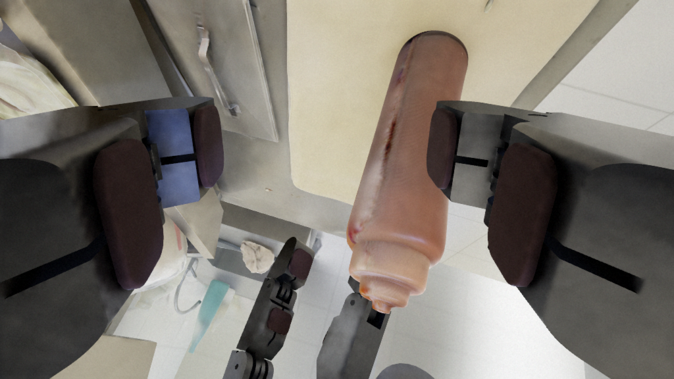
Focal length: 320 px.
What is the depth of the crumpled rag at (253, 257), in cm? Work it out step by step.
True size ≈ 11.0 cm
Endpoints: (241, 251), (270, 266)
Size in pixels = √((270 − 241)² + (266 − 251)²) = 33 px
Depth = focal length × true size / size in pixels = 320 × 11.0 / 33 = 106.7 cm
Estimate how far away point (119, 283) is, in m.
0.063
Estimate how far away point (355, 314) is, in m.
0.262
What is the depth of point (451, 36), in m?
0.295
